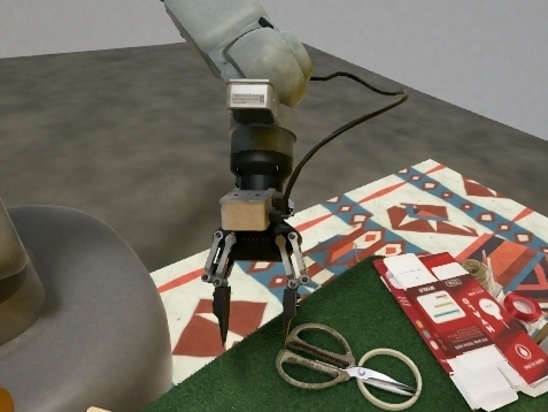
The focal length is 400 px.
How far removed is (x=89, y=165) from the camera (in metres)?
1.547

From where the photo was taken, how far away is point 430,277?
675mm

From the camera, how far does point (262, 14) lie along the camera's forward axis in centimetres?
49.8

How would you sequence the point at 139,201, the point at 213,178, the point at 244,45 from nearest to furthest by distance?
the point at 244,45
the point at 139,201
the point at 213,178

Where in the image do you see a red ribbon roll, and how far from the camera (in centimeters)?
(535,314), 83.0 centimeters

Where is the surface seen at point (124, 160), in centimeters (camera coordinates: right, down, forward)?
(-55.6, -16.9, 158.7)

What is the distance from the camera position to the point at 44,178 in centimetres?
145.7

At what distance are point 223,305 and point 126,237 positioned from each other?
879 mm

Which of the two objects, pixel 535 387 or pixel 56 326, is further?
pixel 56 326

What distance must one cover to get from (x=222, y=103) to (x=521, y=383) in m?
1.885

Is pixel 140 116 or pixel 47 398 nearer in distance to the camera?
pixel 47 398

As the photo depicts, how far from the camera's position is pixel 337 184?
1.507 metres

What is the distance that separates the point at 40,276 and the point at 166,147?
1.080 meters

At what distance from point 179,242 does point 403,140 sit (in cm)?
117.8

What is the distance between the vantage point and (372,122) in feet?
6.643

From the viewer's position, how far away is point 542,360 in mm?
544

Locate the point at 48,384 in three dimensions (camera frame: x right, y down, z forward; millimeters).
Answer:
(-284, 228, 532)

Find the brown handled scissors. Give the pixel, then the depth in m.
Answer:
[336,372], 0.527 m

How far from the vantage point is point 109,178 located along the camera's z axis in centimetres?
147.4
